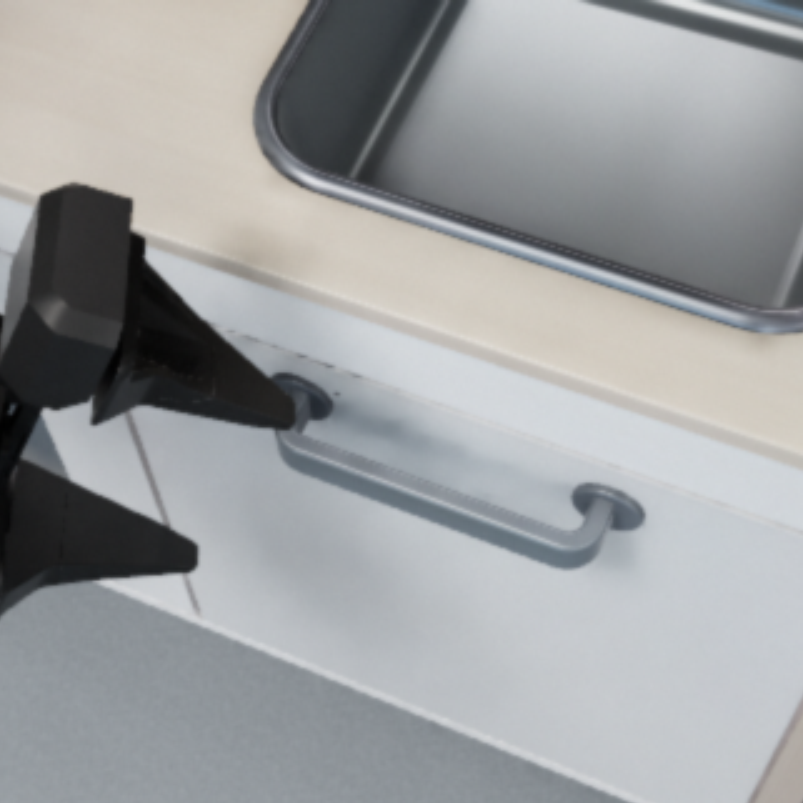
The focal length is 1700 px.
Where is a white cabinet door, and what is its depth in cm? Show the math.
Location: (549, 659)
Edge pixels: (135, 424), (802, 695)
Size in pixels = sqrt((802 - 135)^2 + (695 - 424)^2) = 720 px
Actual size: about 31.4 cm
Distance from the camera = focal length * actual size / size in pixels = 1700 * 31.4 / 720 = 74.1 cm
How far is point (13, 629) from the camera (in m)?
1.157
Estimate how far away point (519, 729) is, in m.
0.909
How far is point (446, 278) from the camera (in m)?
0.585
